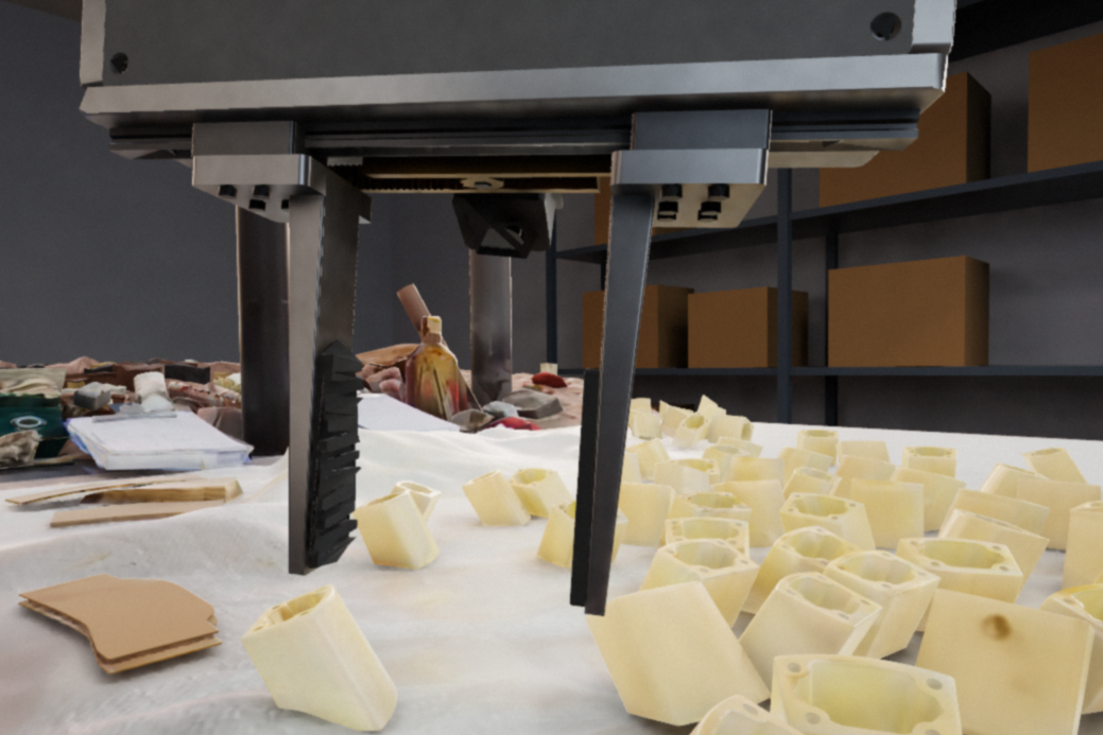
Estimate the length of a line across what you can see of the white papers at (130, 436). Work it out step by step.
True size ≈ 18.2 cm
Edges: (70, 435), (235, 438)
Size in the image = √((235 - 70)² + (438 - 435)²) = 165 px
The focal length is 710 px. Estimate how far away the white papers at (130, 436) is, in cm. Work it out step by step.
Distance from the camera = focal length · true size / size in the image = 710 · 18.2 / 165 = 78.3 cm
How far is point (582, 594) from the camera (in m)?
0.139
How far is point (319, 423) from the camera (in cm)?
15.2
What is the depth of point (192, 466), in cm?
73.9
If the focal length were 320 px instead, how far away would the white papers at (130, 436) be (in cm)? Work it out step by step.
Distance from the camera = focal length · true size / size in the image = 320 · 18.2 / 165 = 35.3 cm
